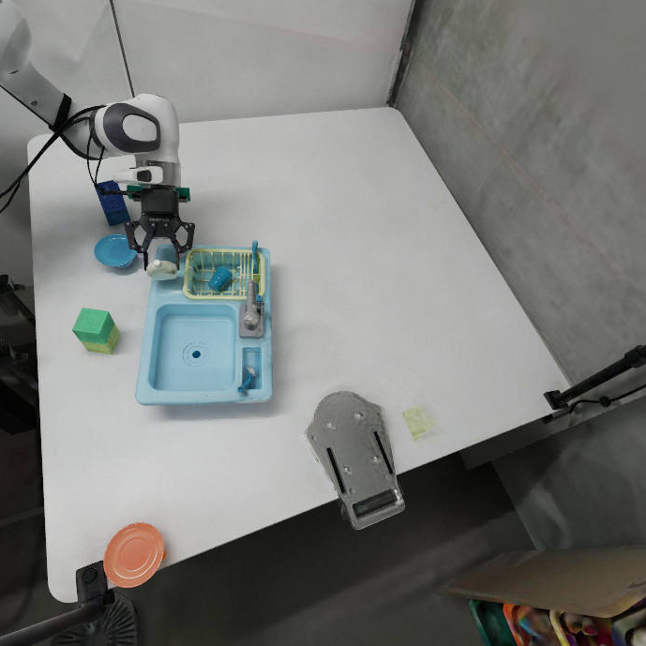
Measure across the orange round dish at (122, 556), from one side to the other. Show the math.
Physical size ≈ 9.8 cm
Opposite edges: (113, 535), (153, 574)
Apparent size = sqrt((153 - 113)^2 + (574 - 535)^2) = 56 px
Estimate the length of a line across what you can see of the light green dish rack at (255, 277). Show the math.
Physical size ≈ 18.3 cm
Opposite edges: (184, 274), (265, 274)
Apparent size = 265 - 184 = 81 px
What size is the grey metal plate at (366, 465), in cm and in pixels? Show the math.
Physical size ≈ 27.8 cm
Opposite edges: (329, 394), (390, 516)
Apparent size = sqrt((390 - 329)^2 + (516 - 394)^2) = 136 px
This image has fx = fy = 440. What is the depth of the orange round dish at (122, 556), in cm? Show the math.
Depth = focal length * physical size / apparent size = 440 * 9.8 / 56 = 77.0 cm
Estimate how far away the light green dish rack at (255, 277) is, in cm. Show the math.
Depth = focal length * physical size / apparent size = 440 * 18.3 / 81 = 99.4 cm
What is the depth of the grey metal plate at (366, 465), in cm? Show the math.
Depth = focal length * physical size / apparent size = 440 * 27.8 / 136 = 89.9 cm
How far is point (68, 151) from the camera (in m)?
1.277
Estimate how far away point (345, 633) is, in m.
1.394
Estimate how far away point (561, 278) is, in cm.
111.6
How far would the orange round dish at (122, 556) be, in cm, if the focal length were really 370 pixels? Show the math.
Depth = focal length * physical size / apparent size = 370 * 9.8 / 56 = 64.8 cm
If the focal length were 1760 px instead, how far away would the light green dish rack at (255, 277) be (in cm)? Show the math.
Depth = focal length * physical size / apparent size = 1760 * 18.3 / 81 = 397.6 cm
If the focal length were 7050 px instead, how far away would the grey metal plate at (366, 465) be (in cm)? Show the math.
Depth = focal length * physical size / apparent size = 7050 * 27.8 / 136 = 1441.1 cm
